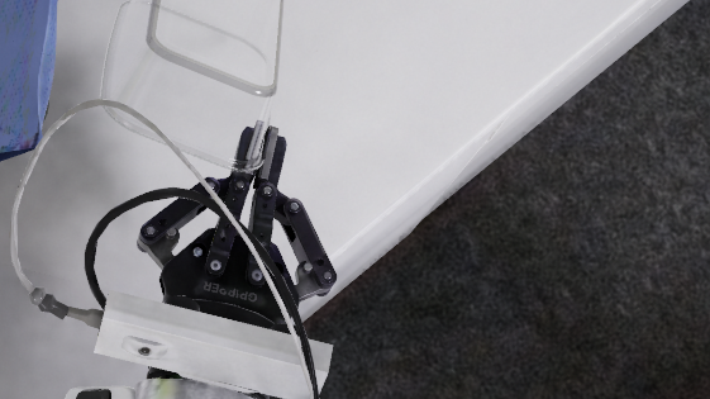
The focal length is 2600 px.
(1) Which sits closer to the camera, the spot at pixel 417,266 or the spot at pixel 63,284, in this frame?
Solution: the spot at pixel 63,284
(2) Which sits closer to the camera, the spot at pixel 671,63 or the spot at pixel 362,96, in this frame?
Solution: the spot at pixel 362,96
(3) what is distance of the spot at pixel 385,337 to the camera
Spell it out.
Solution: two hundred sixty-three centimetres
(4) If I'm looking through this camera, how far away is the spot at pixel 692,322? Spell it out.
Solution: two hundred sixty-six centimetres
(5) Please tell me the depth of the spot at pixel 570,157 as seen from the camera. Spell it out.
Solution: two hundred sixty-seven centimetres
